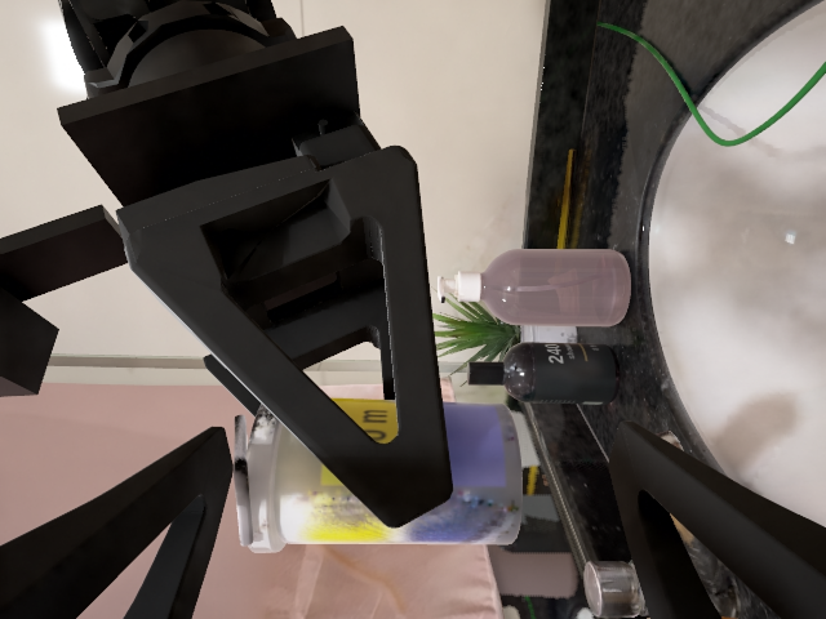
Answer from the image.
Tell the distance of the fingers tips to the pump soap bottle at (537, 275).
About 35.0 cm.
How far forward of the tool tip is the green cord, along the tool axis?
Something like 31.2 cm.
Which way is the chrome tap at (611, 589), left or right of the gripper jaws?
Right, as far as I can tell.
How far forward must the end effector still travel before its fingertips draw level with the black shampoo bottle at (532, 383)?
Looks like 28.5 cm.
